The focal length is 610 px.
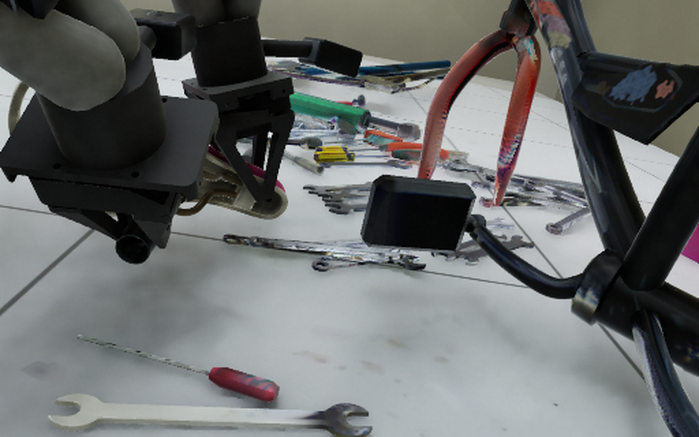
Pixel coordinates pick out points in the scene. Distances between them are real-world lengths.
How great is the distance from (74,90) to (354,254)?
29.3 centimetres

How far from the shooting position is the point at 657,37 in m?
1.735

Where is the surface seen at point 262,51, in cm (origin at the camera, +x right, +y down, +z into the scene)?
(-6.8, -13.2, 47.8)

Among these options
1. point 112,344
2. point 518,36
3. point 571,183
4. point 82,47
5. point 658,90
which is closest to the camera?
point 82,47

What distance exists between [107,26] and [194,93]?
0.204 metres

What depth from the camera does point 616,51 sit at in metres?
1.996

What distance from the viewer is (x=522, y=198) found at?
31.34 inches

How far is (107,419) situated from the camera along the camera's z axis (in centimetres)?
28.5

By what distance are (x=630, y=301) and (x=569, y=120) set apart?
0.158 m

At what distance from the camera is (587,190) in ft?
1.431

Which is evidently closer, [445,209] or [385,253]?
[445,209]

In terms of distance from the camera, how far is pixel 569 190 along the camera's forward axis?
2.832 ft

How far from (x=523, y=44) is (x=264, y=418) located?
16.71 inches

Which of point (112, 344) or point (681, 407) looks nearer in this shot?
point (681, 407)

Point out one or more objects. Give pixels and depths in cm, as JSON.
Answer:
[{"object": "pale open-ended spanner", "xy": [193, 415], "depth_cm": 29.6}, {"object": "orange handled pliers", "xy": [402, 152], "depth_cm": 91.5}, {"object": "small red screwdriver", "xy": [266, 393], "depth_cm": 31.6}]

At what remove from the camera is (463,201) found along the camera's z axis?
439mm

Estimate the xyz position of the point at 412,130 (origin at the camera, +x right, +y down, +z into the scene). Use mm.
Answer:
(108, -150, 1032)

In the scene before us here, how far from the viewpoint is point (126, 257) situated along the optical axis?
38.9 cm
